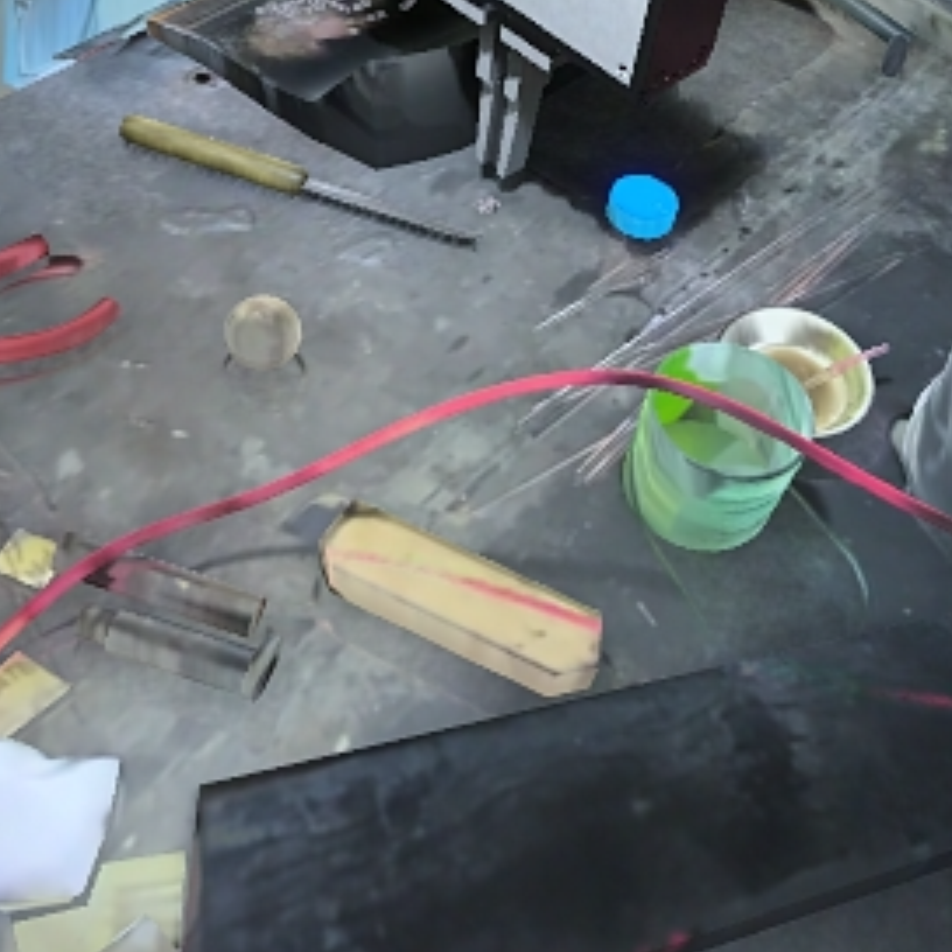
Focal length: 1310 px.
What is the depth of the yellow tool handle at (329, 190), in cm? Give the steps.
Physical size ≈ 15.5 cm
Endpoints: (122, 125), (475, 237)
Size in the image = √((475 - 122)² + (237 - 125)²) = 370 px
Depth = focal length × physical size / size in the image = 1310 × 15.5 / 370 = 54.9 cm
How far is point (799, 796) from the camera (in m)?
0.403
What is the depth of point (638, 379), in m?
0.420
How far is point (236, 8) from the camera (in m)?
0.610
